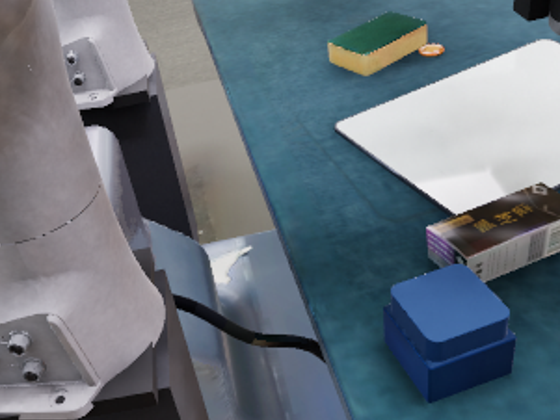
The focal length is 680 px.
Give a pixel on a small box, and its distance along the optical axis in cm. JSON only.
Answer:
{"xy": [546, 227], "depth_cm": 56.5}

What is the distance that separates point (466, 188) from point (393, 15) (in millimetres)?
359

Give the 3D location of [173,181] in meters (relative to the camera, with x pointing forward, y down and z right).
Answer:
(1.003, -0.043, -0.158)

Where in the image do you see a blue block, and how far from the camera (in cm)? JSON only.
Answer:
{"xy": [440, 315], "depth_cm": 47.2}

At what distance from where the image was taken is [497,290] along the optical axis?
1.849 ft

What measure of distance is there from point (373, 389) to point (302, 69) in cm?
51.9

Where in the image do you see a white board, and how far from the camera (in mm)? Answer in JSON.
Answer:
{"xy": [488, 108], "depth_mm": 768}

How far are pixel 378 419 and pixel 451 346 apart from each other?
0.237ft

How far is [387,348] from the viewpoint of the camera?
0.528m

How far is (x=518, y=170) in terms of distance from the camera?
67.6cm

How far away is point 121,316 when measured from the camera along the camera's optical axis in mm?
509

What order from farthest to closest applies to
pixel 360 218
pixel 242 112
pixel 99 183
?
pixel 242 112
pixel 360 218
pixel 99 183

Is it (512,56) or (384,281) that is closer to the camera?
(384,281)

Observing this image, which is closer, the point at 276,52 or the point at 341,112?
the point at 341,112

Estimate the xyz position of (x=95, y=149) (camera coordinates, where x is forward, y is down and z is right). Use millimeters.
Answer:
(761, -69, -210)

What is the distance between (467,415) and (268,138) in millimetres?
406

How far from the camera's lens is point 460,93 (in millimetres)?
800

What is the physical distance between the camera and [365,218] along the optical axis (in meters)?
0.654

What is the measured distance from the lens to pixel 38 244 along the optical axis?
0.442 metres

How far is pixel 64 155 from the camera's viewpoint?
429 millimetres
